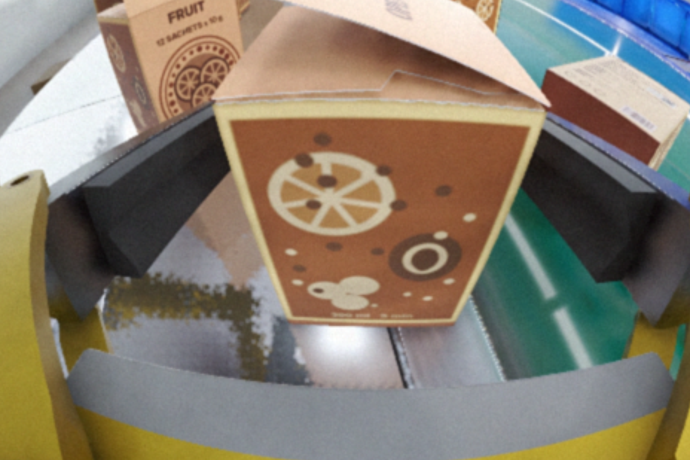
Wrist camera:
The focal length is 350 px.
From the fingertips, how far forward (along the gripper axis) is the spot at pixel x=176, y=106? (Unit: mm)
Something like 67 millimeters.
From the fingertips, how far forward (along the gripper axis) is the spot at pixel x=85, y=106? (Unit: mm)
Something like 169 millimeters.
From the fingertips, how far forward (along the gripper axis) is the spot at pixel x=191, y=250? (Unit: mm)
Something like 6 millimeters.
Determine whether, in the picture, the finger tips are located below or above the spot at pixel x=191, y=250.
The finger tips appear above the spot at pixel x=191, y=250 in the picture.
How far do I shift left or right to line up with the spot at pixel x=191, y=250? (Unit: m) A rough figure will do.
Estimate: 0.09 meters to the left.
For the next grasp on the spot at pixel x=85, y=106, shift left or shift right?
Looks like left.
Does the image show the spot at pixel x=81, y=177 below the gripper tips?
Yes.
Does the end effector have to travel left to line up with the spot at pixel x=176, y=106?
Yes
